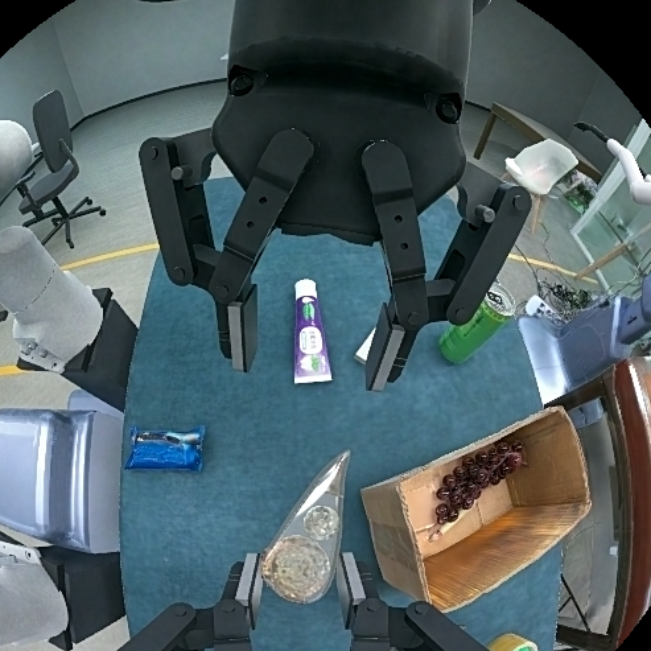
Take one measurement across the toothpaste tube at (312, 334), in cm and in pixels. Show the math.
Real span ≈ 13.1 cm
Edges: (312, 295), (312, 381)
Span in the image = 381 - 295 = 86 px
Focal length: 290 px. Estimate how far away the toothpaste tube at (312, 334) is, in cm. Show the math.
Depth = focal length × real span / span in the image = 290 × 13.1 / 86 = 44.2 cm
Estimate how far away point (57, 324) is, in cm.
35.7
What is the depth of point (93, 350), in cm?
43.8
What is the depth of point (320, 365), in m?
0.414
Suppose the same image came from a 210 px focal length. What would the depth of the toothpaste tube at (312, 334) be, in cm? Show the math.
Depth = focal length × real span / span in the image = 210 × 13.1 / 86 = 32.0 cm
